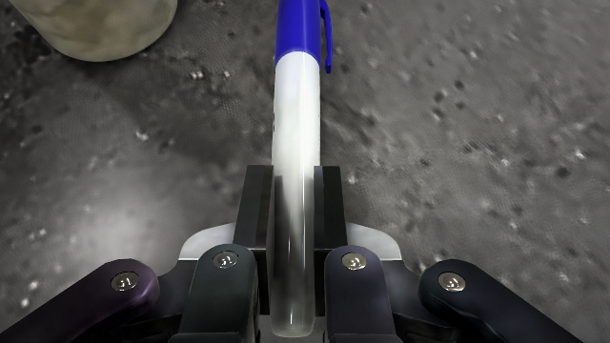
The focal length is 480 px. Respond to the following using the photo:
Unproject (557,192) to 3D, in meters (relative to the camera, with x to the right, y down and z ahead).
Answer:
(0.101, 0.009, 0.193)

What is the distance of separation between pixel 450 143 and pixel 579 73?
0.234ft

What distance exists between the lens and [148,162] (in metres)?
0.199

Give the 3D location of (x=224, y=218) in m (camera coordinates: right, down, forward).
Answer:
(-0.032, 0.019, 0.189)

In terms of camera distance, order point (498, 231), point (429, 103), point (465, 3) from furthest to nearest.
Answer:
1. point (465, 3)
2. point (429, 103)
3. point (498, 231)

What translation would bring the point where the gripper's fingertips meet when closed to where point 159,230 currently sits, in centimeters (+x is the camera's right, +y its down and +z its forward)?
(-5.3, 1.6, 4.5)

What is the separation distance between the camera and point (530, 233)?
18.6 centimetres

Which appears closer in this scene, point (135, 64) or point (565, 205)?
point (565, 205)

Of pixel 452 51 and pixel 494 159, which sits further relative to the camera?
pixel 452 51

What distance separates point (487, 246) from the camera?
184 millimetres

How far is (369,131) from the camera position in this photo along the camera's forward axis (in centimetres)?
20.4

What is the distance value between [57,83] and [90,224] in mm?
71

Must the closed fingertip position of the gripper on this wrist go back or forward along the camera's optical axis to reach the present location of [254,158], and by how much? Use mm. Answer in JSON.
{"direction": "forward", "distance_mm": 57}

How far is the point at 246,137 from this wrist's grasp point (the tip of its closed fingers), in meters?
0.068

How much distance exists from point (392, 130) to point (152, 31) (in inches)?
4.51

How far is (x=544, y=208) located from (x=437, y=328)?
0.402 ft

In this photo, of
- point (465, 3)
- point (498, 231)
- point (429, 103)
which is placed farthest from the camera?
point (465, 3)

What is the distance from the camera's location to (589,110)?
0.681 feet

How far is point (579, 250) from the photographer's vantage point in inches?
7.21

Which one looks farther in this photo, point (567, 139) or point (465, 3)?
point (465, 3)

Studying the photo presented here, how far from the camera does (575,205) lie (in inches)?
7.50

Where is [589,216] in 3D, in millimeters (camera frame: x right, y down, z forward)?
(112, 18, 189)

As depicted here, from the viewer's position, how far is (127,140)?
0.666ft

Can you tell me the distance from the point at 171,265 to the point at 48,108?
0.092 meters

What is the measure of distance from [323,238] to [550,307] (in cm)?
11.4

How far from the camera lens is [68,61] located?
21.9 cm

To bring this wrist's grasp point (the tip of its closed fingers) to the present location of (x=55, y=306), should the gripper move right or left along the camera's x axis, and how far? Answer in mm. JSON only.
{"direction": "left", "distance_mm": 42}
